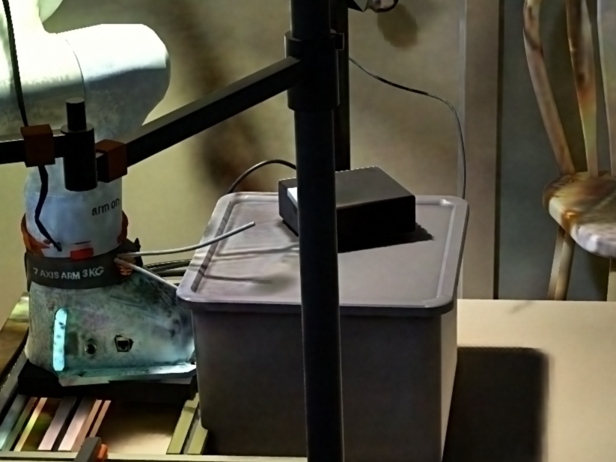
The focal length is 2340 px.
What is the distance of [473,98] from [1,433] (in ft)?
4.66

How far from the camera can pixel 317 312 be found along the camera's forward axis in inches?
90.77

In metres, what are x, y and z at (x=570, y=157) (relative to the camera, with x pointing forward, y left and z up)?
(3.827, -0.429, 0.120)

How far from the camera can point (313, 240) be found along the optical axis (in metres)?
2.28

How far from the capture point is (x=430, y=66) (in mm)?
3803

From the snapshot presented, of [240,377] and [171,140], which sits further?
[240,377]

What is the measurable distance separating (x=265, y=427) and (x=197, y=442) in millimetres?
78

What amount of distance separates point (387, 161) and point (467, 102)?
16.4 cm

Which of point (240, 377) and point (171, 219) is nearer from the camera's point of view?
point (240, 377)

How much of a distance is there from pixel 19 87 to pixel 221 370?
0.38 meters

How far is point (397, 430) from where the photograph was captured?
8.417ft

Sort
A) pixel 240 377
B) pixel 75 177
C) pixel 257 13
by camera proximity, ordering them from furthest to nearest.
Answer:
pixel 257 13, pixel 240 377, pixel 75 177

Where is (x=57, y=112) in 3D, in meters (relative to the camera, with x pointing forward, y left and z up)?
(2.589, 0.277, 0.130)

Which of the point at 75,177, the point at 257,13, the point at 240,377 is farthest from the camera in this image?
the point at 257,13

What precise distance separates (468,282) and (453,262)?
4.371 ft

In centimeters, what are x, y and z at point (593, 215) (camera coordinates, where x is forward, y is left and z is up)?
(366.7, -44.7, 2.5)

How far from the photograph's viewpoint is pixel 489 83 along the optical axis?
3809 millimetres

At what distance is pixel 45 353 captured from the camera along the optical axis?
106.39 inches

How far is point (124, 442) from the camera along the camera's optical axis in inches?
104.98

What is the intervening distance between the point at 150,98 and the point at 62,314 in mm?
265

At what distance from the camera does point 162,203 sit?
3780 millimetres

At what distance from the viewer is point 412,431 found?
100.95 inches

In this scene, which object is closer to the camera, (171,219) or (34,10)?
(34,10)
